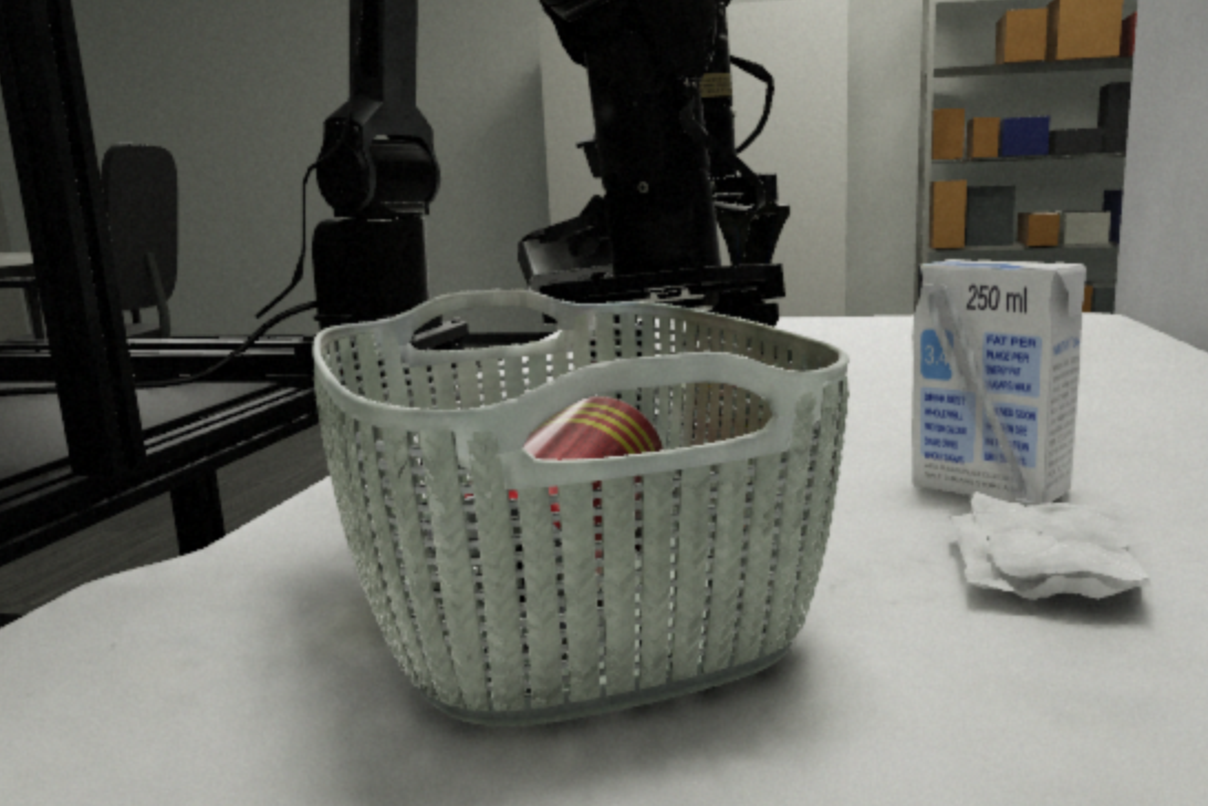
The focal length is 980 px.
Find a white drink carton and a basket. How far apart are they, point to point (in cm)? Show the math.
White drink carton: at (961, 408), depth ≈ 45.1 cm
Basket: at (755, 528), depth ≈ 27.1 cm
Gap across the image ≈ 12.0 cm
Depth gap = 45.1 - 27.1 = 18.0 cm
Total distance = √(gap across the image² + depth gap²) = √(12.0² + 18.0²) = 21.6 cm
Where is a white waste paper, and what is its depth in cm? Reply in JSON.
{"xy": [1069, 554], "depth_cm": 33.3}
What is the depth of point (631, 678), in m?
0.273
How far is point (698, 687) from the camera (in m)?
0.286
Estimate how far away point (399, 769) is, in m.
0.256
